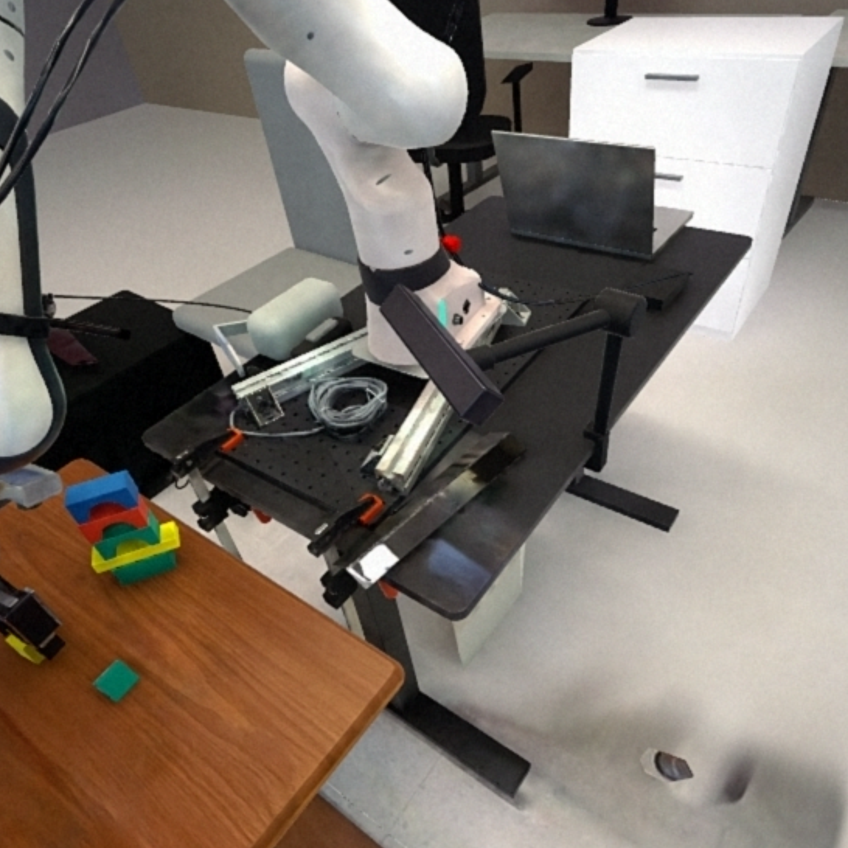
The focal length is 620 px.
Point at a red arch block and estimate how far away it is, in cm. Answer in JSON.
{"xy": [93, 530], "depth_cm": 64.4}
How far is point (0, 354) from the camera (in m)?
0.427
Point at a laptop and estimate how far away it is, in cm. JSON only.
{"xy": [581, 194], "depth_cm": 114.2}
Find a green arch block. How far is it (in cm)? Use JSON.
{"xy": [121, 533], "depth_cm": 66.2}
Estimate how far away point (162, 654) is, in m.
0.637
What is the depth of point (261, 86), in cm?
166.7
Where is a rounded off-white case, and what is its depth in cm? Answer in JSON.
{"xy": [322, 302], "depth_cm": 106.1}
